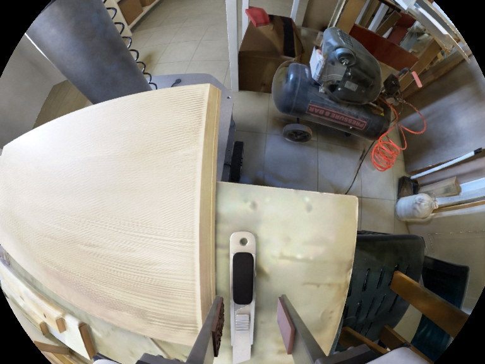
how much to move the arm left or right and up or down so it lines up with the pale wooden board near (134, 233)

left: 107 mm / up: 60 mm

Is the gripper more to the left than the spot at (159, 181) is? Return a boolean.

false

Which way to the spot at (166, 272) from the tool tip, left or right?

left

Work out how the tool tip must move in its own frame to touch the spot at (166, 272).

left: 74 mm / up: 27 mm / forward: 8 mm

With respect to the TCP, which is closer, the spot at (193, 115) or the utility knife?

the utility knife

